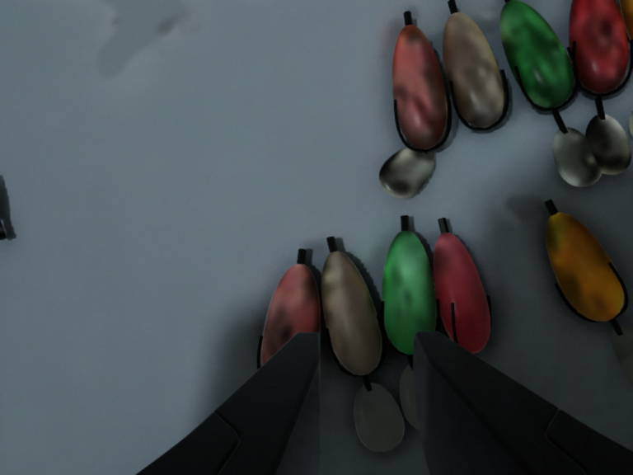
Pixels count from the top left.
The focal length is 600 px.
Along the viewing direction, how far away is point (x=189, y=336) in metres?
0.166 m, roughly.

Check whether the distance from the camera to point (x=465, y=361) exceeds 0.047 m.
Yes

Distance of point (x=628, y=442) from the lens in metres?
Estimated at 0.159 m.

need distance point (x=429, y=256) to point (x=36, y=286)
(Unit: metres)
They're about 0.110 m apart.

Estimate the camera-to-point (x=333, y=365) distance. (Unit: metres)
It's 0.164 m away.

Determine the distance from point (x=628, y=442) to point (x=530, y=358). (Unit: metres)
About 0.033 m, straight-line.

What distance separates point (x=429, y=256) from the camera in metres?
I'd estimate 0.168 m.

